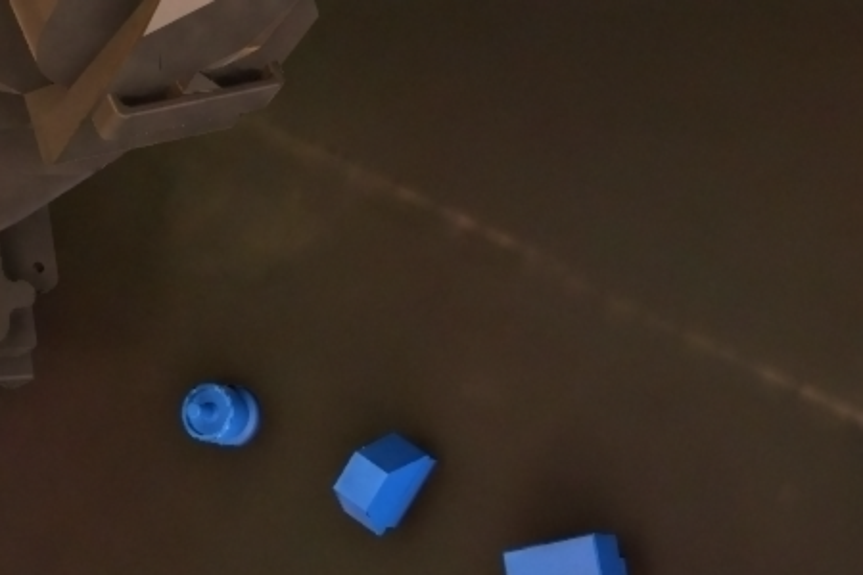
Input: open gripper how much for the small blue cylinder seen at (209, 403) (mm)? Answer in a sentence.
Output: The physical width of the small blue cylinder seen at (209, 403) comes out to 14 millimeters.
Input: Quick one: depth of the small blue cylinder seen at (209, 403) (mm)? Answer in a sentence.
Output: The distance between the lens and the small blue cylinder seen at (209, 403) is 661 millimeters.
